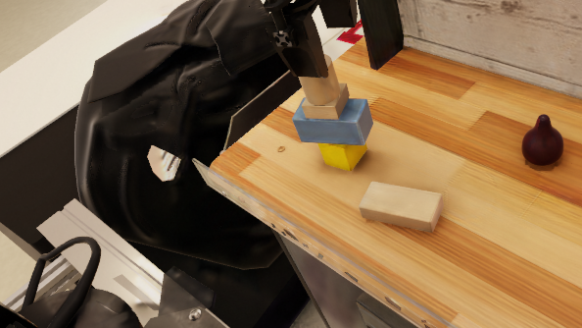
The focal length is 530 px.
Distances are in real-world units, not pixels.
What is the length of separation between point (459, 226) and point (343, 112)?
132mm

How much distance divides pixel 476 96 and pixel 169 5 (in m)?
0.611

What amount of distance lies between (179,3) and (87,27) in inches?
6.58

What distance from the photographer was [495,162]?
426 millimetres

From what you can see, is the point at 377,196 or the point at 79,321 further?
the point at 377,196

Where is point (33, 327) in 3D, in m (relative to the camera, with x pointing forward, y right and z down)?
(0.249, -0.113, 0.073)

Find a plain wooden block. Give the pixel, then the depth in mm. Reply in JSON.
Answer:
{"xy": [410, 212], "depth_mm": 398}

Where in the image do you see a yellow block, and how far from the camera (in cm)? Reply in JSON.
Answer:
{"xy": [349, 161], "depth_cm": 46.2}

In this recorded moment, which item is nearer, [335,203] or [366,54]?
[335,203]

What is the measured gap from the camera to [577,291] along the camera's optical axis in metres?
0.328

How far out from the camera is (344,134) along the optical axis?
17.39 inches

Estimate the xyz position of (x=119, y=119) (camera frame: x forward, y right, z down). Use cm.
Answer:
(62.8, -19.0, -4.9)

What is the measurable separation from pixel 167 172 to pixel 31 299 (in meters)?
0.311

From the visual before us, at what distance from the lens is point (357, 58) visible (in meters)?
0.592

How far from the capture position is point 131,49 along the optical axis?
73.2 centimetres

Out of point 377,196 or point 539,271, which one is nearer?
point 539,271

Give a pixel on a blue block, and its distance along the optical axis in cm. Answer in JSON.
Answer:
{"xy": [351, 129], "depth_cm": 43.4}

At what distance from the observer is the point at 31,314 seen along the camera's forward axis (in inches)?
11.64

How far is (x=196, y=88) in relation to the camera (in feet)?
2.102

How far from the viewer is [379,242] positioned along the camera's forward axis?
40.8 cm
